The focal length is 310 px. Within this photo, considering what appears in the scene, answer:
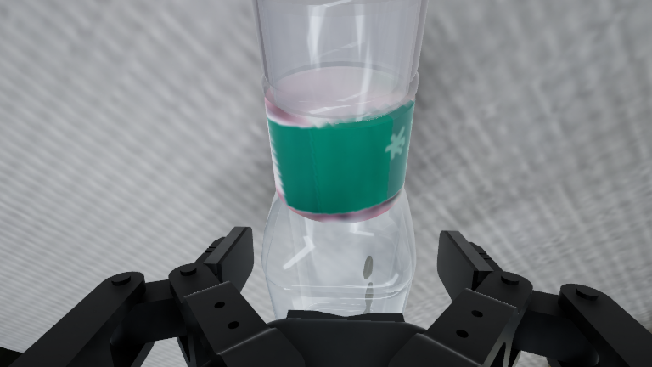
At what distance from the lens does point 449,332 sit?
0.222 ft

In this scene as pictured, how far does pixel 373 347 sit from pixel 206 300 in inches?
1.66

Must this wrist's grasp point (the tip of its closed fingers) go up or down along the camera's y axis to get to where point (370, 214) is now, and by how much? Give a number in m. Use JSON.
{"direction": "up", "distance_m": 0.019}

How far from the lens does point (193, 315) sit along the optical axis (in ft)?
0.243

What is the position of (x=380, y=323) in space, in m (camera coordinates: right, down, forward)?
(0.014, 0.035, 0.080)

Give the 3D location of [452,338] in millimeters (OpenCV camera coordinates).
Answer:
(26, 33, 66)

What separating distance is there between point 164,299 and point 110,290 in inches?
0.58

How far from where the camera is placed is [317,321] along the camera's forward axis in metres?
0.080

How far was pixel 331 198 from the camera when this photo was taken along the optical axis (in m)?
0.087

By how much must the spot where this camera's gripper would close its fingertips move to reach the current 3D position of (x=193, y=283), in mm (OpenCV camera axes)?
(-49, 2, -55)

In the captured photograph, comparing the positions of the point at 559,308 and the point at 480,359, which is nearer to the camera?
the point at 480,359

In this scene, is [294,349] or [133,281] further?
[133,281]

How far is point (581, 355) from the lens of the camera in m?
0.088

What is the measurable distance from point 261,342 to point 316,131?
0.047 metres

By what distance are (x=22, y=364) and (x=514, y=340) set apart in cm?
12.4

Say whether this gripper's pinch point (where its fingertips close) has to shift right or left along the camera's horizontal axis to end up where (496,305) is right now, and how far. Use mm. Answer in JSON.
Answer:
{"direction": "right", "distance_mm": 33}

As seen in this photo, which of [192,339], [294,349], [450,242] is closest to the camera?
[294,349]

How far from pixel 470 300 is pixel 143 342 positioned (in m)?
0.096

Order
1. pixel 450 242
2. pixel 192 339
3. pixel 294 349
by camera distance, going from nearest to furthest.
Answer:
pixel 294 349 < pixel 192 339 < pixel 450 242

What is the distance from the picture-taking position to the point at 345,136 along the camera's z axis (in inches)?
2.97

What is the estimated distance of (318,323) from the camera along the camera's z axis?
8.0 centimetres

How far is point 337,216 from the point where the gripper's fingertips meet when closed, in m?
0.062

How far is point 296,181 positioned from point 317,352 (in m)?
0.043

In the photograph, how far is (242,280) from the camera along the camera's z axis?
0.132m

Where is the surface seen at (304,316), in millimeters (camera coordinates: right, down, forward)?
(-6, 35, 84)

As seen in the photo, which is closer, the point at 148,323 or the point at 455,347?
the point at 455,347

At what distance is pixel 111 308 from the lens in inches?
3.29
